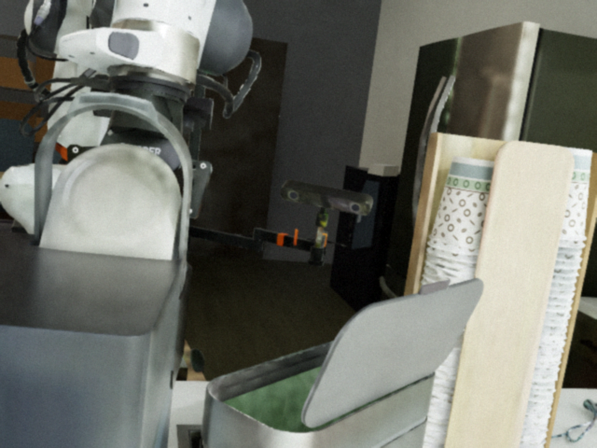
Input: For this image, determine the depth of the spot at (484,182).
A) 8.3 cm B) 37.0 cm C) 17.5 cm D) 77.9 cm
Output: D
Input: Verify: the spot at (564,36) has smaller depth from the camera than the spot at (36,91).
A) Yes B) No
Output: B
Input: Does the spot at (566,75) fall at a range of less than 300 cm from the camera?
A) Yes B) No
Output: A
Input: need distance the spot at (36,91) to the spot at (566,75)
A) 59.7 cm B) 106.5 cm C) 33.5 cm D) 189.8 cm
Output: D
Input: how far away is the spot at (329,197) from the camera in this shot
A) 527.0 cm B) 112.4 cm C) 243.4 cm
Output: B
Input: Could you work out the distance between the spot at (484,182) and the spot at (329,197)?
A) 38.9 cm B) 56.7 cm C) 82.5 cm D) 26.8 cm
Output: A
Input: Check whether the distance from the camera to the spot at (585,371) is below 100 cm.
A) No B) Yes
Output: A
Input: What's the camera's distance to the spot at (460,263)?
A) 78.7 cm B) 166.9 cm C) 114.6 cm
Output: A
